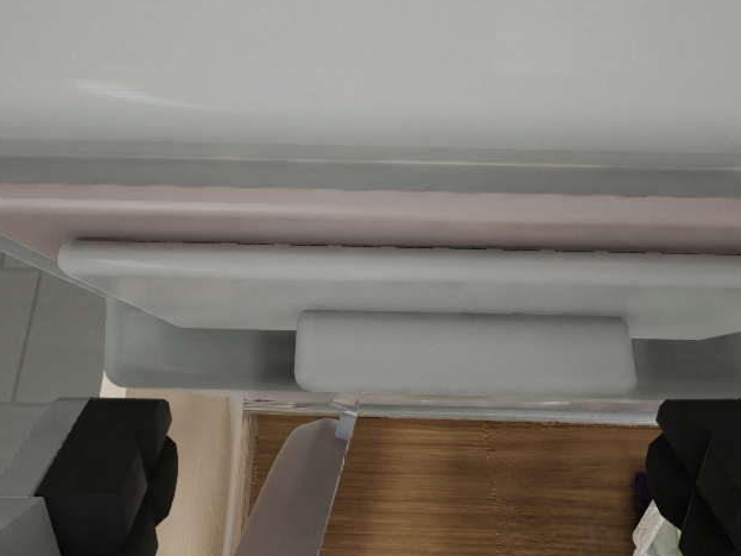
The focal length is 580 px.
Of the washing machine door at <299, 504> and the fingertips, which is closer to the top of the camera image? The fingertips
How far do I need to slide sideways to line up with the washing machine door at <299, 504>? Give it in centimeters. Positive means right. -3
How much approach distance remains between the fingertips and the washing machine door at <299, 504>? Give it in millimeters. 75
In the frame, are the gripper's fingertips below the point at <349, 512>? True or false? False
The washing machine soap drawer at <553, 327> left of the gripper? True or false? False
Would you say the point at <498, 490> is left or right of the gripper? right
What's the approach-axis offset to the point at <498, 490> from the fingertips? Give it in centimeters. 27
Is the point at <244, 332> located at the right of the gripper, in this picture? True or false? False
